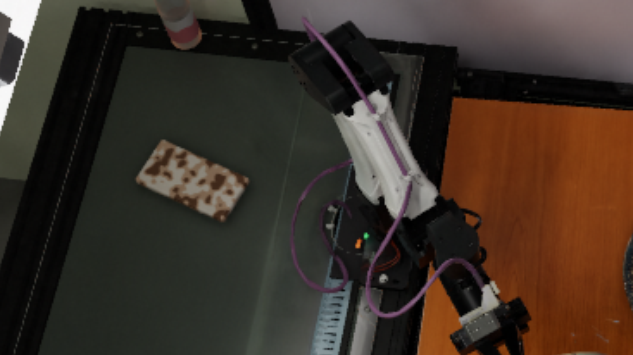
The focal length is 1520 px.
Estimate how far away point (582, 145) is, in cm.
225.3
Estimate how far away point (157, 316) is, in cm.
217.4
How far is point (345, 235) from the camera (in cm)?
220.4
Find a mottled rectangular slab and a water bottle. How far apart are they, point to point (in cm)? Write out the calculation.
Mottled rectangular slab: at (185, 176), depth ≈ 225.1 cm
Water bottle: at (180, 30), depth ≈ 230.1 cm
Difference in the image plane ≈ 22.5 cm
Depth difference = 230.1 − 225.1 = 5.0 cm
Straight-line distance = √(difference in the image plane² + depth difference²) = √(22.5² + 5.0²) = 23.0 cm
